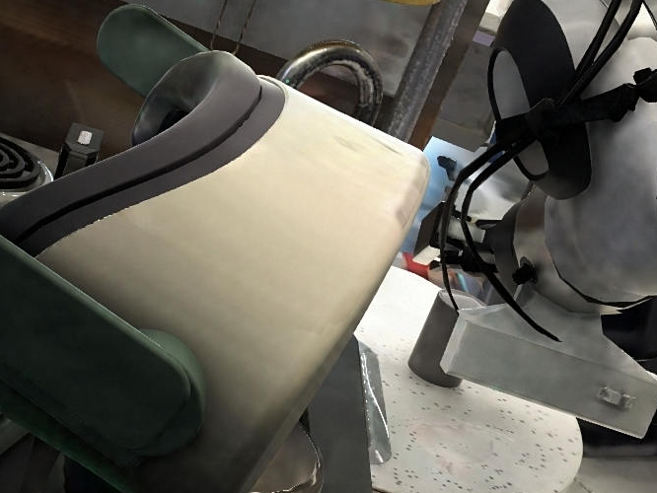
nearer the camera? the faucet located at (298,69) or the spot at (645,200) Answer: the spot at (645,200)
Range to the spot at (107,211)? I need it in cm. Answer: around 38.3 cm
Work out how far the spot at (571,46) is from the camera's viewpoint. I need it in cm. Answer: around 75.5 cm
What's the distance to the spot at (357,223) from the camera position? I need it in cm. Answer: around 41.1 cm
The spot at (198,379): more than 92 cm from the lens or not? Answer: no
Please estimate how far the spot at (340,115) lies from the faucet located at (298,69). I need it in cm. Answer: around 59.5 cm
